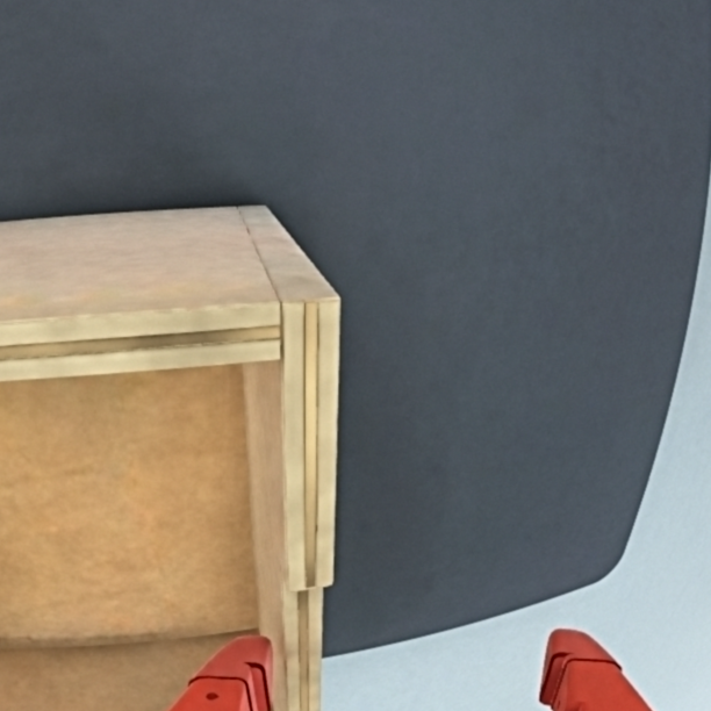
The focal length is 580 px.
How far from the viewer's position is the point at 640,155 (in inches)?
5.75

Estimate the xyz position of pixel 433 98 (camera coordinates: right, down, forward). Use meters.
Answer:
(0.018, -0.057, 0.121)

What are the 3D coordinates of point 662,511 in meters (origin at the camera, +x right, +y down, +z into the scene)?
(0.130, 0.068, 0.219)

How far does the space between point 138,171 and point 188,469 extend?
0.221 ft

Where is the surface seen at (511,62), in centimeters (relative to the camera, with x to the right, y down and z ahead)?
(3.8, -6.9, 12.4)

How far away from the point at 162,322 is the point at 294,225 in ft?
0.244

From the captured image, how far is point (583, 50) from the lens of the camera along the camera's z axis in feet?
0.423

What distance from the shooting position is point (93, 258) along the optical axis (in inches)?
2.78

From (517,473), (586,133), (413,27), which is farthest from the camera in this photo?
(517,473)

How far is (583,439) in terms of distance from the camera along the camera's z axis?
17.7cm

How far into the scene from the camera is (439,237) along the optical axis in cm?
13.4

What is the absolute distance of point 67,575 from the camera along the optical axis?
0.425ft

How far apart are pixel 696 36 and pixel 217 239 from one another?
159 millimetres

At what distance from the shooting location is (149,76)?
3.96 inches

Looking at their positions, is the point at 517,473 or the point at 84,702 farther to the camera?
the point at 517,473

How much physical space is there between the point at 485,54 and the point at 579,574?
18.7cm

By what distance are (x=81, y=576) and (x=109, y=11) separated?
132 millimetres

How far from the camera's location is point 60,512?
123 mm

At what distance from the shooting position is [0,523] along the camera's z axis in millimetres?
119

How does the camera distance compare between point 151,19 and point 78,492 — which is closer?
point 151,19

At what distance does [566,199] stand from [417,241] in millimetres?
45

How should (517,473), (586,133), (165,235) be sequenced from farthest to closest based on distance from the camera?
(517,473)
(586,133)
(165,235)
